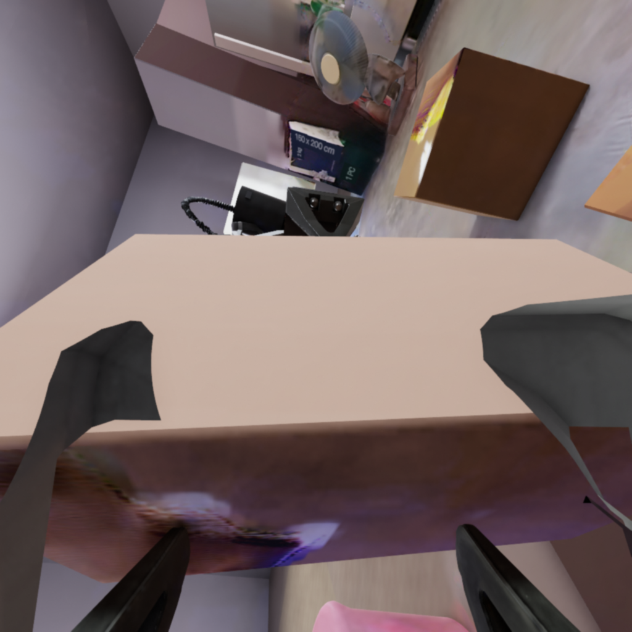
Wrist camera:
distance camera to the cardboard box at pixel (x=474, y=110) (centimetres) = 44.9
range the point at (x=600, y=45) to the cardboard box at pixel (x=474, y=110) (centimetres) = 22.2
depth at the point at (x=95, y=511) (centimetres) = 7.9
the point at (x=604, y=611) depth estimate (centimetres) = 26.8
the point at (x=547, y=153) distance from viewpoint (centimetres) = 47.9
true distance the point at (x=562, y=508) to the point at (x=261, y=203) (centimetres) = 34.1
